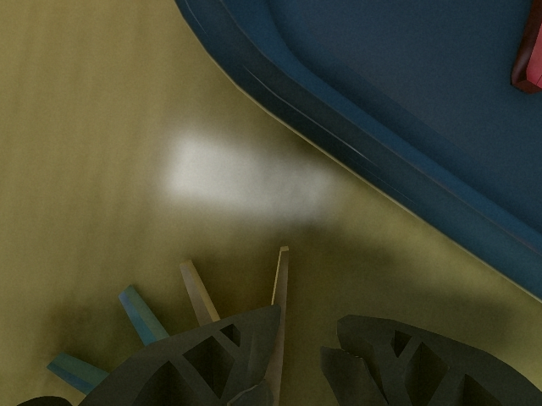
Operator: In three-dimensional space, how far apart are the blue clothespin @ (90, 375) and the spot at (216, 405)? A rough figure will do.
Robot: around 9cm
Operator: Pick the nearer of the spot at (334, 363) and the spot at (442, 26).
Robot: the spot at (334, 363)
Operator: what is distance between the spot at (334, 363) and the spot at (475, 97)
A rough figure will do.
Robot: around 9cm
Operator: I'm wondering how far the spot at (442, 26) is from the spot at (323, 40). A rough figure will do.
Robot: around 3cm
